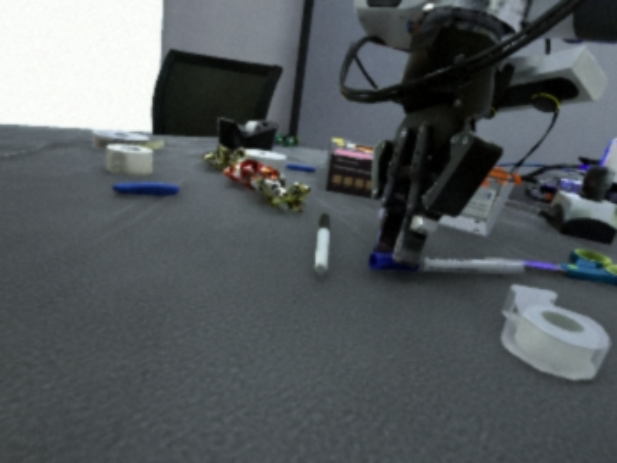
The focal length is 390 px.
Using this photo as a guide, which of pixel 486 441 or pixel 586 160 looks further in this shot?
pixel 586 160

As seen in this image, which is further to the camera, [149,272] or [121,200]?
[121,200]

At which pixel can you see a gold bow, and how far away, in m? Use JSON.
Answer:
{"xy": [302, 190], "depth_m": 0.464}

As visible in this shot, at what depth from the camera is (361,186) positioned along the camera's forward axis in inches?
23.31

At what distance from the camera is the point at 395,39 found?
0.349 meters

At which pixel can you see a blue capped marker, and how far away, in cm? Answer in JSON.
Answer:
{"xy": [510, 270], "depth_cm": 36.8}

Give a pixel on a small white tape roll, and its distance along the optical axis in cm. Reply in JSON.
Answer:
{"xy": [565, 351], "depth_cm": 21.6}

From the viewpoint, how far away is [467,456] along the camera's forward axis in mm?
158

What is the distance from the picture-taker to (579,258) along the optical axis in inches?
17.19

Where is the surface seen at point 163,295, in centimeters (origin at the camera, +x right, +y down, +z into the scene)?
(-8.7, 3.9, 23.5)

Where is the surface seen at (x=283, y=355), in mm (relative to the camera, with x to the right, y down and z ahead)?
(-13, 64, 201)

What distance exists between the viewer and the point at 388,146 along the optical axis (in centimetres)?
35.7

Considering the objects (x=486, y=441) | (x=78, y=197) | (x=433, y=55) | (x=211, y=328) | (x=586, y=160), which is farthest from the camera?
(x=586, y=160)

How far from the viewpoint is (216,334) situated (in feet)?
0.683

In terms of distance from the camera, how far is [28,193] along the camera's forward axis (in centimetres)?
36.1

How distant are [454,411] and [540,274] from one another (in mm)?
272

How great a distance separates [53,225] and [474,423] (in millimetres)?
314

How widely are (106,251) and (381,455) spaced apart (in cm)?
22.4

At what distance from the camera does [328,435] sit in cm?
15.6

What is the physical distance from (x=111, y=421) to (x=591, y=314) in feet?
1.151

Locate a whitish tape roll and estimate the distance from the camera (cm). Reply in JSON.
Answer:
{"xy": [121, 158], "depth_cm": 47.5}
